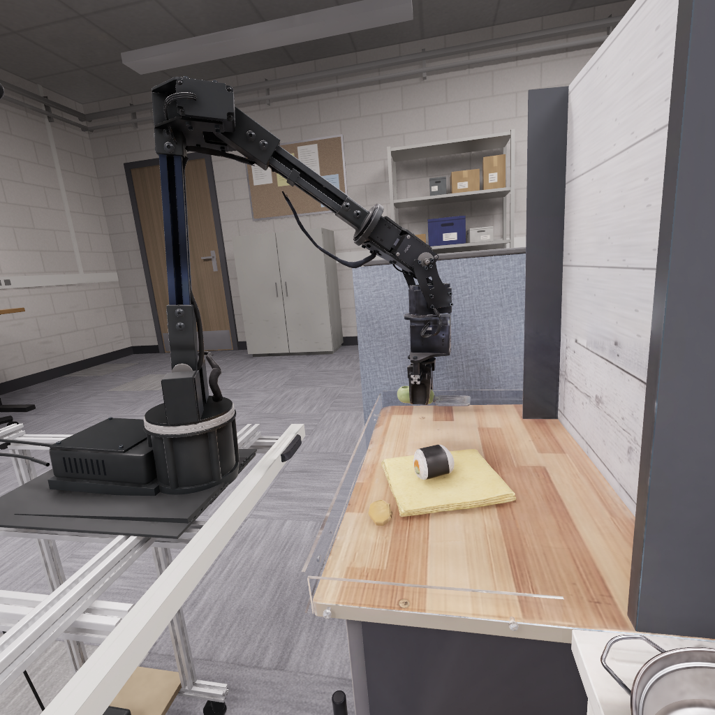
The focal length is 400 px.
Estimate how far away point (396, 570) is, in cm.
30.5
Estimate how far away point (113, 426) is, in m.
0.492
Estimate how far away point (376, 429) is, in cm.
57.0
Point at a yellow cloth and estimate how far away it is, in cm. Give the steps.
Location: (466, 494)
Opposite edges: (390, 488), (497, 474)
Apparent size = sqrt((497 - 390)^2 + (488 - 474)^2) = 108 px
Physical size: about 11.0 cm
Distance from the camera = focal length * physical size / apparent size = 400 * 11.0 / 108 = 40.7 cm
